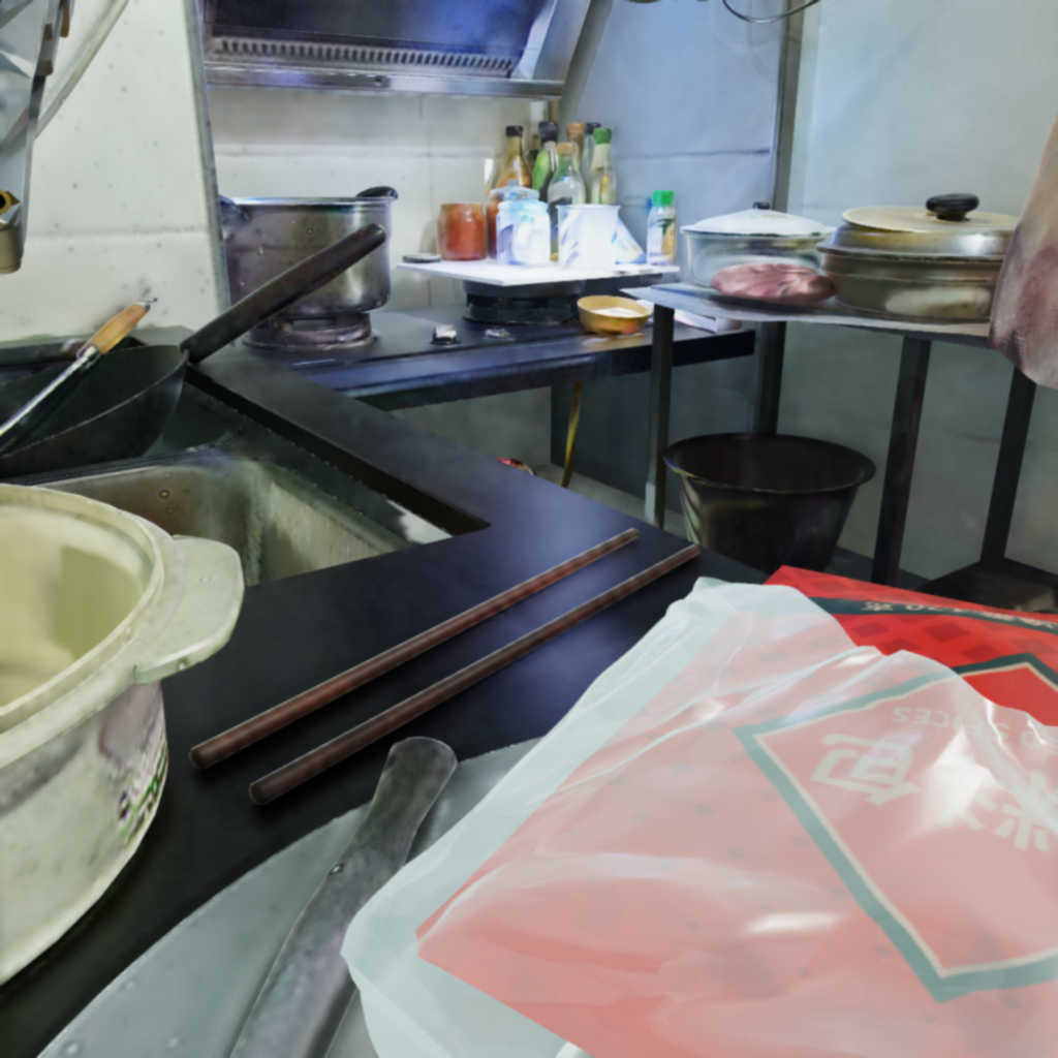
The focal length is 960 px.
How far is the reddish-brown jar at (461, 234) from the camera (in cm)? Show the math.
True size: about 10.7 cm
Opposite edges: (461, 202), (461, 261)
Apparent size = 261 - 202 = 59 px
Depth = focal length * true size / apparent size = 960 * 10.7 / 59 = 174.1 cm
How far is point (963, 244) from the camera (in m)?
1.086
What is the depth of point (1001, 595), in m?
1.231
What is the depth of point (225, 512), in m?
0.743
